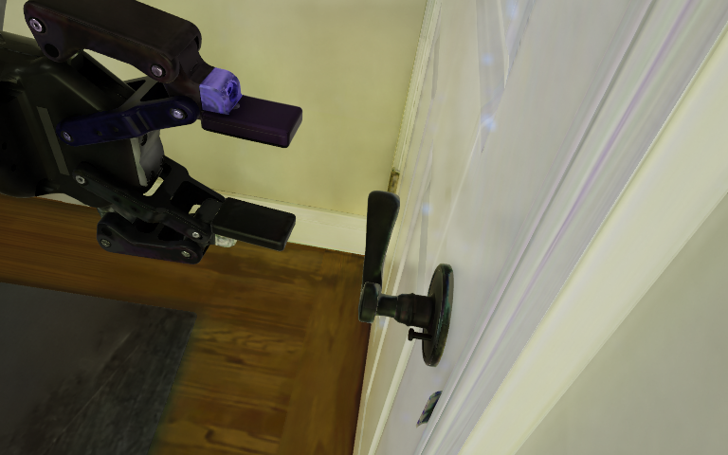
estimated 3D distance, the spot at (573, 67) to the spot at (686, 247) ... 0.101 metres
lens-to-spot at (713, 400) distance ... 0.089 metres
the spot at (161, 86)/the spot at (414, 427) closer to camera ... the spot at (161, 86)
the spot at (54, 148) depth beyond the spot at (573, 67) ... 0.071 metres
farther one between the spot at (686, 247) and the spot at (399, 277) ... the spot at (399, 277)
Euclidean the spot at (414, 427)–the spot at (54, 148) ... 0.282 metres
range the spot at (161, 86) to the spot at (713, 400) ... 0.230 metres
